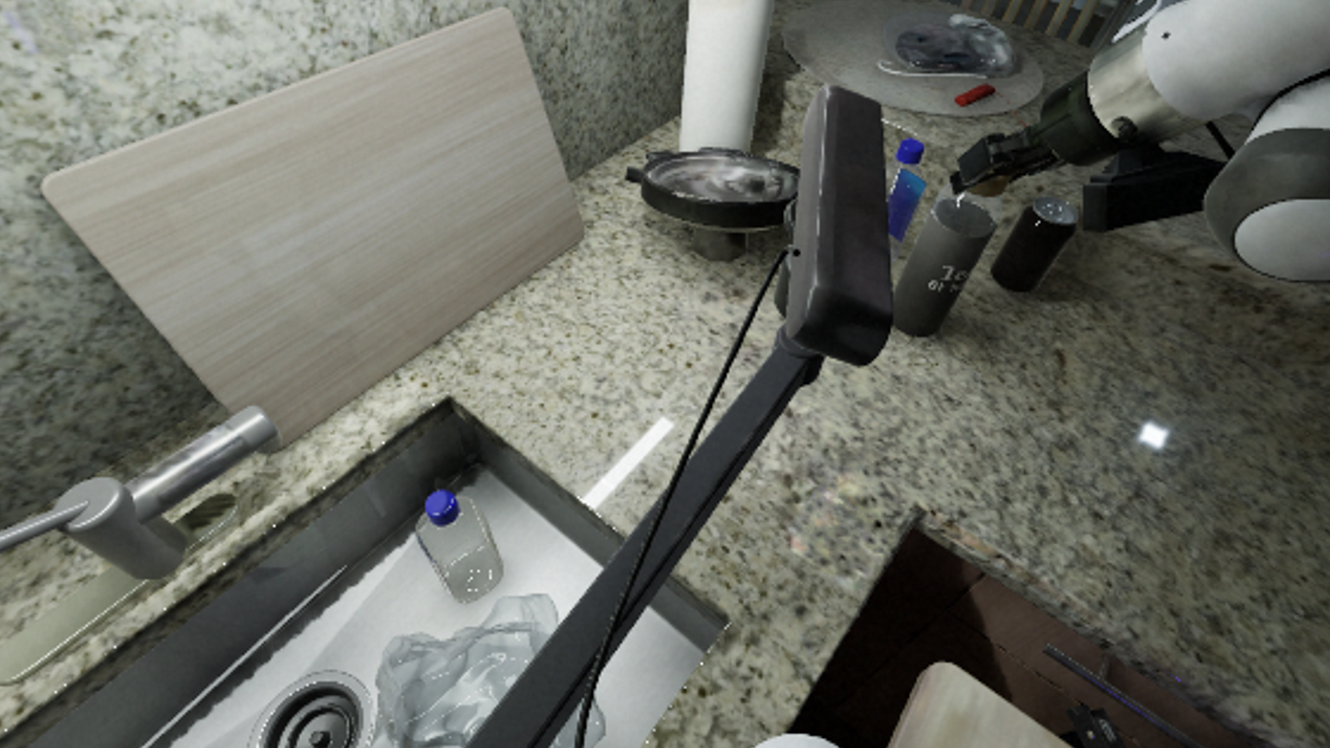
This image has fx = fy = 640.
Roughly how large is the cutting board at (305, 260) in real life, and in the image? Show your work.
Actual size ≈ 45.3 cm
Edges: (149, 318), (562, 165)
Size in the image = √((562 - 149)² + (318 - 165)²) = 440 px
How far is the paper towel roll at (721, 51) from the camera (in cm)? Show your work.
Actual size ≈ 10.9 cm
Edges: (686, 49), (764, 55)
Size in the image = √((764 - 686)² + (55 - 49)²) = 78 px
Depth = focal length · actual size / size in the image = 640 · 10.9 / 78 = 89.4 cm
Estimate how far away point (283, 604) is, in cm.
68.3
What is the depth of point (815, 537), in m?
0.619
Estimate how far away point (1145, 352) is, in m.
0.811
